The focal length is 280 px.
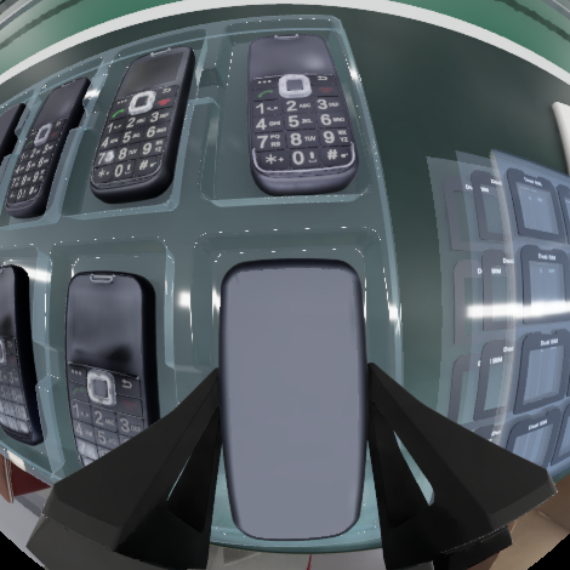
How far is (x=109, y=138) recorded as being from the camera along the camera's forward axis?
0.122 meters

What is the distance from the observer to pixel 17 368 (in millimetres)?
109

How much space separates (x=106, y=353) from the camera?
11.0cm

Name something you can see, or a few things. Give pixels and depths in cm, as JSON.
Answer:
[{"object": "large translucent sheet", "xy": [569, 351], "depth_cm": 10.2}, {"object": "black keypad phone", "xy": [144, 155], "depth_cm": 11.9}]

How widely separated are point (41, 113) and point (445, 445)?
30.2 centimetres

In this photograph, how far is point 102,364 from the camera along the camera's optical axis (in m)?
0.109

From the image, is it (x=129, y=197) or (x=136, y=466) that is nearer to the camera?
(x=136, y=466)

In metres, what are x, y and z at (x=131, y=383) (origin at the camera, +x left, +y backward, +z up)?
(0.068, -0.107, -0.046)

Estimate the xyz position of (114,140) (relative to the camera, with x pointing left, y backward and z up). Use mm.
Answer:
(98, -122, 79)

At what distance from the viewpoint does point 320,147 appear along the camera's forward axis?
0.118 metres

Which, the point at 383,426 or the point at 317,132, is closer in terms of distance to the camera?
the point at 383,426

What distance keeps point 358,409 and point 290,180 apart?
0.316 feet

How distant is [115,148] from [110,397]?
12.9cm

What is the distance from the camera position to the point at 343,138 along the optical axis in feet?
0.382

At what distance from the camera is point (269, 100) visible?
12.1 centimetres

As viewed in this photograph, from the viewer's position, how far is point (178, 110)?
0.125 m

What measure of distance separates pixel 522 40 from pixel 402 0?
0.583ft

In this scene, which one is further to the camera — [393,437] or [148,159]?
[148,159]
